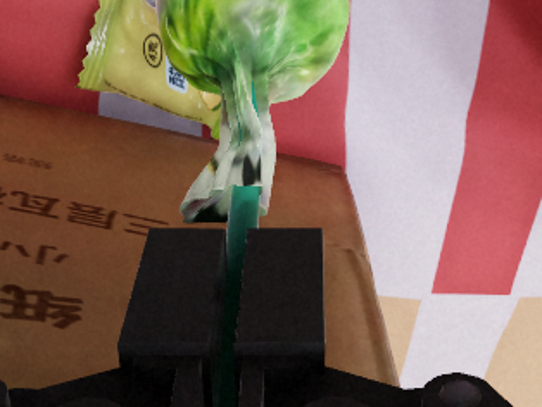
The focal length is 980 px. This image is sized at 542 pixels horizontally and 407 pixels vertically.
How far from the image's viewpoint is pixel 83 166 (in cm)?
24.1

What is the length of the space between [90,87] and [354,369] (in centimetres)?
10.6

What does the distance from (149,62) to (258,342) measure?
17.3cm

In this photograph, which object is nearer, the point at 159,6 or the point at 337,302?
the point at 159,6

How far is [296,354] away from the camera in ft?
0.279

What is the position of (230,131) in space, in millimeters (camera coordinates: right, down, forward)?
(-5, -8, 116)

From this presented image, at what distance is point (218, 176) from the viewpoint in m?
0.111

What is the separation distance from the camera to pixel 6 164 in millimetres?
231

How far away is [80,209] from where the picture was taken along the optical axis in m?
0.223

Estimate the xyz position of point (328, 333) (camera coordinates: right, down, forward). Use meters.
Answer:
(0.012, 0.028, 0.212)

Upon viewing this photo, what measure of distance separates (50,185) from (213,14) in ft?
0.393

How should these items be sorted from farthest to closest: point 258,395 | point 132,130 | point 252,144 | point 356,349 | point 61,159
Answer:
point 132,130 → point 61,159 → point 356,349 → point 252,144 → point 258,395

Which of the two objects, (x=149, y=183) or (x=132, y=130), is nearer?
(x=149, y=183)

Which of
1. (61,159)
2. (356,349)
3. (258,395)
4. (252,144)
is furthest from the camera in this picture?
(61,159)

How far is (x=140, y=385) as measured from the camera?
0.280ft

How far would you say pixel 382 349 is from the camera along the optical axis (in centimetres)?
21.2

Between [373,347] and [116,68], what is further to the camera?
[116,68]

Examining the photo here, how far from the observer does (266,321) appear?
0.286ft

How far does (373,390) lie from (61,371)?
105 millimetres

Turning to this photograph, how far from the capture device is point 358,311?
222 mm

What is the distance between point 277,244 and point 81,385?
0.079ft

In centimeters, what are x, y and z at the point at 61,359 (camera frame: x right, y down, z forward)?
(-3.8, 2.8, 18.0)
